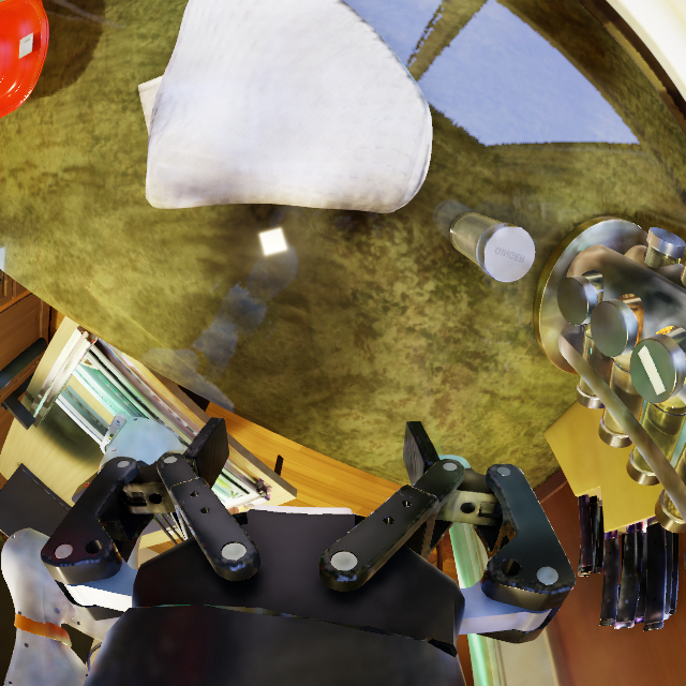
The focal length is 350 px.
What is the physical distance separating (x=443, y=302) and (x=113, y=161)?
1.249 ft

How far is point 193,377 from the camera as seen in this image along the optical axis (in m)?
0.401

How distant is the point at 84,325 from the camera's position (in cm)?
36.9

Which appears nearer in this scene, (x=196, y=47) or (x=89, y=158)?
(x=196, y=47)

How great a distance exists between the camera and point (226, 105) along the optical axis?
0.199m

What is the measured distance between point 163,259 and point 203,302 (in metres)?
0.065

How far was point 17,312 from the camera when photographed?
3.245 ft

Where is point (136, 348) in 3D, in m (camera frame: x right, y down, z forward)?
(-0.259, 0.007, 0.384)

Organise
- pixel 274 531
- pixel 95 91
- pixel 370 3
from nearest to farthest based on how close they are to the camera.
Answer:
pixel 274 531 < pixel 370 3 < pixel 95 91

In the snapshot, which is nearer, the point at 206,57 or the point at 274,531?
the point at 274,531

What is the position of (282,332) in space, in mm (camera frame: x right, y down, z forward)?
(-65, -11, 367)

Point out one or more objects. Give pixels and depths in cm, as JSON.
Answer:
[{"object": "knife", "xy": [658, 549], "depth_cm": 19.9}, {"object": "jar", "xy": [665, 250], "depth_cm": 21.9}, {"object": "spice bottle", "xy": [460, 233], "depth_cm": 28.0}, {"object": "towel", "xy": [217, 104], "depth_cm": 19.8}]

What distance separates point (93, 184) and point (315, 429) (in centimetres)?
39.9

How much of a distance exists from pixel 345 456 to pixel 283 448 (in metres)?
1.381

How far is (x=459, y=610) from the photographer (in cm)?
6.0

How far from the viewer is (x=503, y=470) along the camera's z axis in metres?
0.106

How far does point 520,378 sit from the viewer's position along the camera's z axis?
0.389 metres

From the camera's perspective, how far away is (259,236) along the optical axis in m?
0.316
